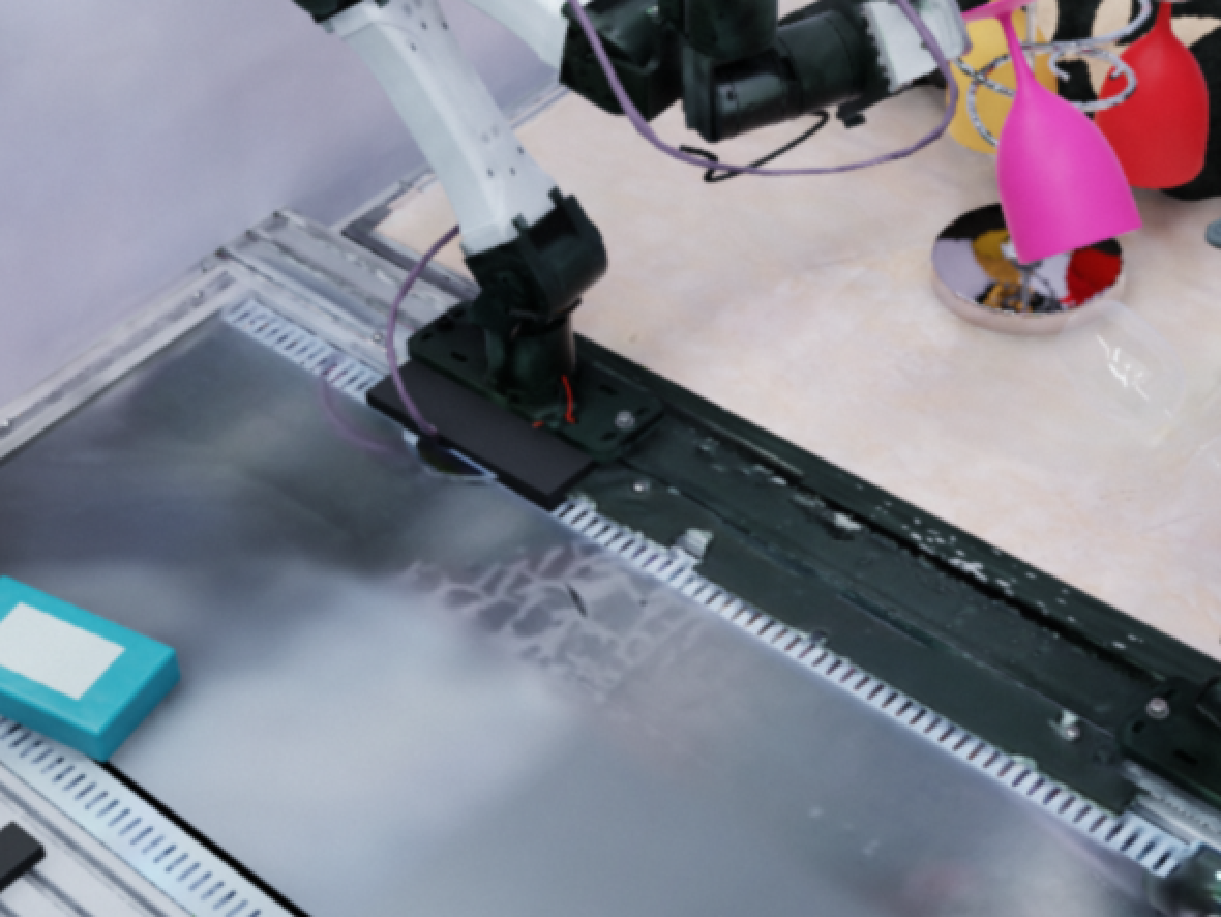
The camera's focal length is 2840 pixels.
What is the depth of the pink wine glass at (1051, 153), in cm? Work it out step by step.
Physical size ≈ 16.7 cm
Endpoints: (1003, 0), (1081, 247)
Size in the image = √((1081 - 1003)² + (247 - 0)²) = 259 px
Distance from the camera = focal length · physical size / size in the image = 2840 · 16.7 / 259 = 183.1 cm
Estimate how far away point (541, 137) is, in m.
2.342
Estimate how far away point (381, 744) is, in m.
1.812
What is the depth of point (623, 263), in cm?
219.1
